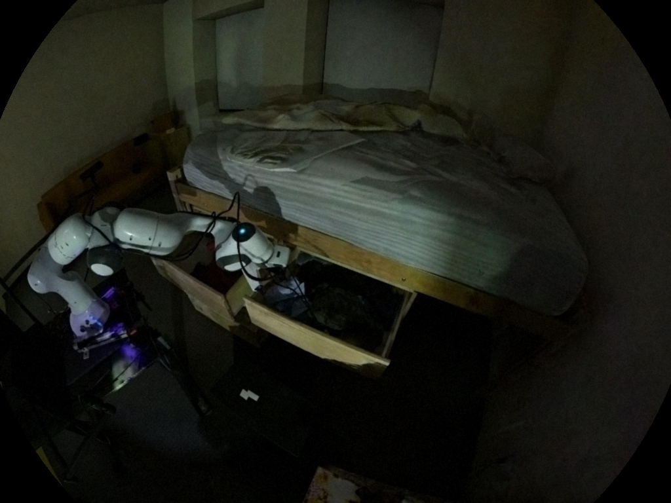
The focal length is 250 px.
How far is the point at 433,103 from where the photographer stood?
177.6 centimetres

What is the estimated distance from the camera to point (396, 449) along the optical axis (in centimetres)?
107.7

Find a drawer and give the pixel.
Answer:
(371, 360)

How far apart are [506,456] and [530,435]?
0.17 metres

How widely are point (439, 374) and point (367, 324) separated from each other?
916mm

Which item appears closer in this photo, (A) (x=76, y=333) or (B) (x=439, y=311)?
(A) (x=76, y=333)

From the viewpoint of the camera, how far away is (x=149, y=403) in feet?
3.52

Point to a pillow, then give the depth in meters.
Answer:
(487, 130), 1.232 meters

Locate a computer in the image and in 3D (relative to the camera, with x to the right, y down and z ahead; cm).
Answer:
(267, 410), at (-27.8, 65.3, 84.6)

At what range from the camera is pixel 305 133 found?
1.06 m

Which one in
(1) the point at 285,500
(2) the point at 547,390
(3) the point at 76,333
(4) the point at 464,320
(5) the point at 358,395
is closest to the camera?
(3) the point at 76,333

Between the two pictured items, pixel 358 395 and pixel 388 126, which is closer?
pixel 388 126

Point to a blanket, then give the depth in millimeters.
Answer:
(297, 145), 932 millimeters

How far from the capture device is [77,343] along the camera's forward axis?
54.7cm

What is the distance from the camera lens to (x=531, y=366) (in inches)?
33.81

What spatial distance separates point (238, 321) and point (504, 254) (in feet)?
5.15

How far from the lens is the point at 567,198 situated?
3.305 feet

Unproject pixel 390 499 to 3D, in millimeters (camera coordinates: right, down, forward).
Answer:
(155, 693, 434)

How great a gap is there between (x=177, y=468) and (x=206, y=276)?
3.906ft

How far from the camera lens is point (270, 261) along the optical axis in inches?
30.53

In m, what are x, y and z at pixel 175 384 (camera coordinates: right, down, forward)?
(-1.032, 0.863, 1.213)
